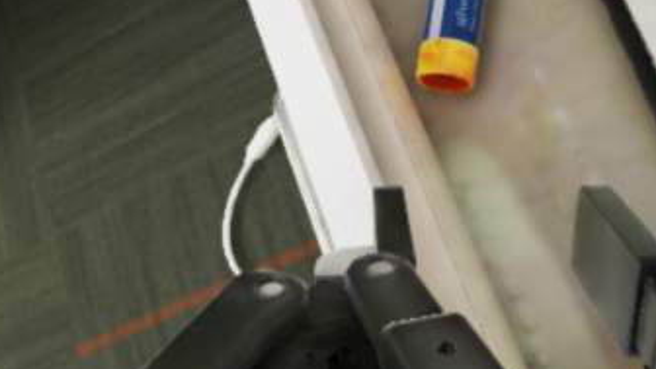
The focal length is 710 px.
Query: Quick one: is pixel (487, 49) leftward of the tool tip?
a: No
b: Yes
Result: a: No
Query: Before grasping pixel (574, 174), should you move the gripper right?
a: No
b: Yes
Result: b: Yes
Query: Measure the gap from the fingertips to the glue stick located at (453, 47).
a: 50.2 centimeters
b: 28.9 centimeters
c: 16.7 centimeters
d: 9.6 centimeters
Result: c: 16.7 centimeters
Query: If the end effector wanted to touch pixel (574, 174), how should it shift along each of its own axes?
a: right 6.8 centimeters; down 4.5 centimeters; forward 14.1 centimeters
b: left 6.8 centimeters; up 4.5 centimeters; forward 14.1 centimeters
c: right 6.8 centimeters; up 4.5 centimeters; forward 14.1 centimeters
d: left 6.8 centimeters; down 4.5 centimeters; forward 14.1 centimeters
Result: a: right 6.8 centimeters; down 4.5 centimeters; forward 14.1 centimeters
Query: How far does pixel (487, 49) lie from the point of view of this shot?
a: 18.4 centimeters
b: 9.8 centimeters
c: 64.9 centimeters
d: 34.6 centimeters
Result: d: 34.6 centimeters
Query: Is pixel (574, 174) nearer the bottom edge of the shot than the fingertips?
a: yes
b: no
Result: b: no
